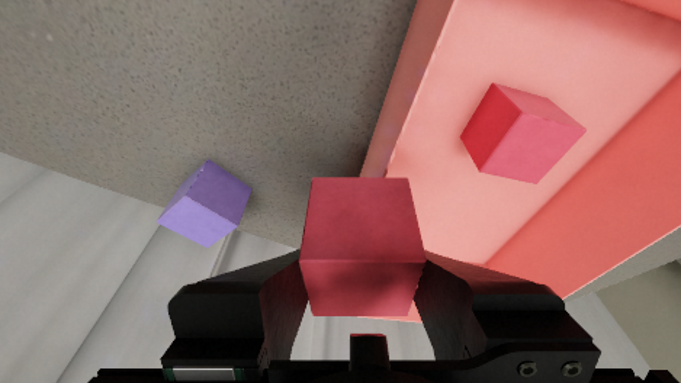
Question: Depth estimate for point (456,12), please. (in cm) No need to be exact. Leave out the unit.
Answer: 19

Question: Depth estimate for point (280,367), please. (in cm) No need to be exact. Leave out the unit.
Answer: 8

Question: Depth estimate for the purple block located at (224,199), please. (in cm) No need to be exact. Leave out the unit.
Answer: 28

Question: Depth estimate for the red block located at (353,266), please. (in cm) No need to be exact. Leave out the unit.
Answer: 12

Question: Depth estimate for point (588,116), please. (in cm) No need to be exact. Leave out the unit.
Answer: 24

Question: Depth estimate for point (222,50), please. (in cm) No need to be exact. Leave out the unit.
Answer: 22

